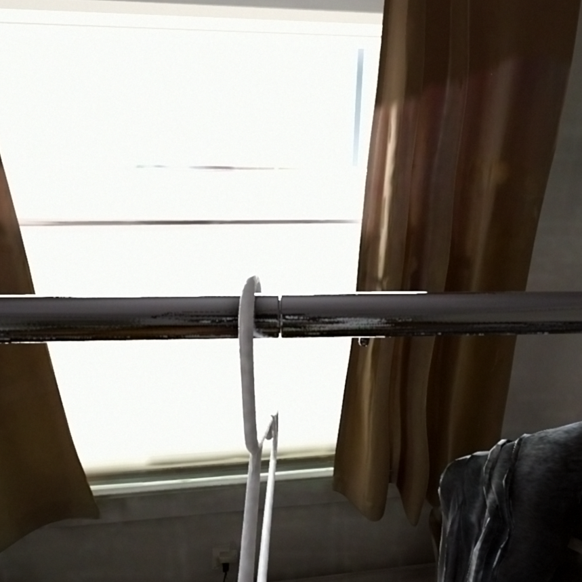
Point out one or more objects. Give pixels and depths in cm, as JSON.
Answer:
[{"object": "clothes rack", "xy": [366, 310], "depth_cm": 17.8}]

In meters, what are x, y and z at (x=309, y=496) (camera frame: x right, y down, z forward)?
(0.071, 0.802, 1.238)

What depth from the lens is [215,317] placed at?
0.568 ft

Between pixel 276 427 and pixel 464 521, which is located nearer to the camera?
pixel 464 521

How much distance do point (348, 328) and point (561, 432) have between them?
0.250 m

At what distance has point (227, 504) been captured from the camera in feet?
3.959

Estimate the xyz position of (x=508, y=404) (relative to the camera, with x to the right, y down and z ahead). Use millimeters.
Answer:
(888, 480, 1355)

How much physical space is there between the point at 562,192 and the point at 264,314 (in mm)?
1437

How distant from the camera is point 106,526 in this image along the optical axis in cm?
125.0

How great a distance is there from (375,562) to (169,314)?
6.015 feet

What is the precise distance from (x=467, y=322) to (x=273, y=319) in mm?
102

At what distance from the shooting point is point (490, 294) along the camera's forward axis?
187 mm

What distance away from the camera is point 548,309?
183 mm

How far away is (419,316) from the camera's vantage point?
0.179 m

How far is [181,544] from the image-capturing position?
1304mm

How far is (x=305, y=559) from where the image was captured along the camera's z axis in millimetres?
1392

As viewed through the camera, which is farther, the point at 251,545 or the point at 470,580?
the point at 470,580

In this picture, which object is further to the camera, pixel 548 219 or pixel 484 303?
pixel 548 219
